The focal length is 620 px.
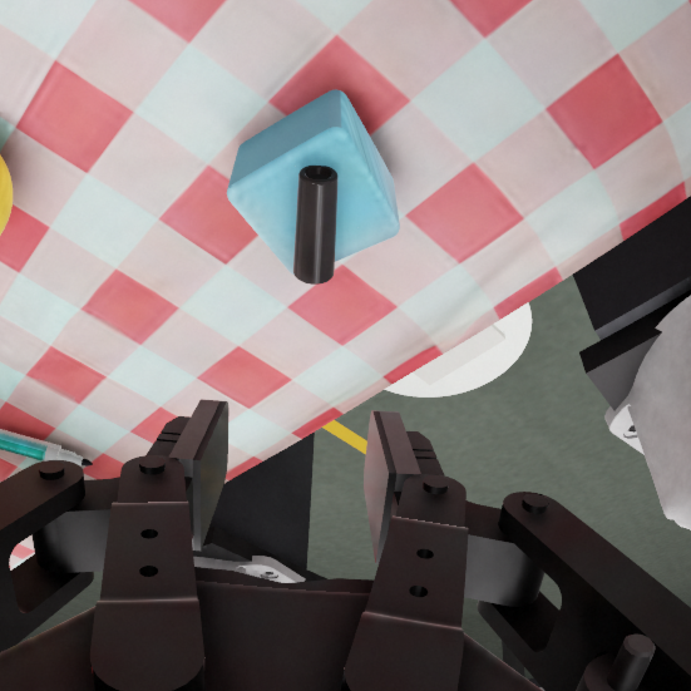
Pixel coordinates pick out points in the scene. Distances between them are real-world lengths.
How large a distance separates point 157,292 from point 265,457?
158 mm

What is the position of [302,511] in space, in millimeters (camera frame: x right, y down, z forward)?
(-42, 172, 627)

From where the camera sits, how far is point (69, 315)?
323 mm

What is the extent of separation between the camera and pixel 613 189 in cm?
26.7

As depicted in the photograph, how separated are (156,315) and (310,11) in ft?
0.60

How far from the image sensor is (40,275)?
0.30m

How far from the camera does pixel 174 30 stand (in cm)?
21.3

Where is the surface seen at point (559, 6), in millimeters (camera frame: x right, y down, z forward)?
(87, -129, 207)

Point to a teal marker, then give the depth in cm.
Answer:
[40, 453], 40.3 cm

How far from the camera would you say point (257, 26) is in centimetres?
21.4

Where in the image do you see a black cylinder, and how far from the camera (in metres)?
(315, 221), 0.219 metres

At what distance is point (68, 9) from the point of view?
0.20 metres

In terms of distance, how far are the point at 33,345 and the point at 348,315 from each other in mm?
190

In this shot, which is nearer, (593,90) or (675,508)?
(593,90)

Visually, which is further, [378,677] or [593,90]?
[593,90]

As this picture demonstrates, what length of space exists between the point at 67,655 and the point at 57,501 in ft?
0.13

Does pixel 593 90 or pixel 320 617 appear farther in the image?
pixel 593 90

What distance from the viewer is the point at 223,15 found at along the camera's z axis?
0.689 ft

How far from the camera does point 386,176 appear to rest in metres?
0.25
